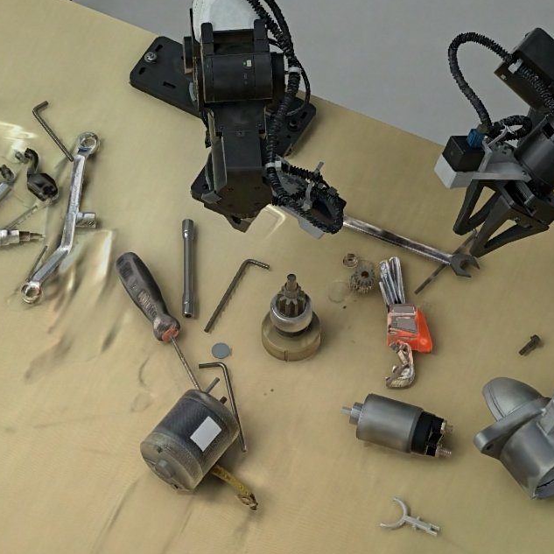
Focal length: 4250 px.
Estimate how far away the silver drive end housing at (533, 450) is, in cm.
432.9
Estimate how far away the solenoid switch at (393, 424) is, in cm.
433.2
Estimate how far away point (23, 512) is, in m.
4.30
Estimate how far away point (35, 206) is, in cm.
449.9
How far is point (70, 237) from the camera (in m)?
4.45
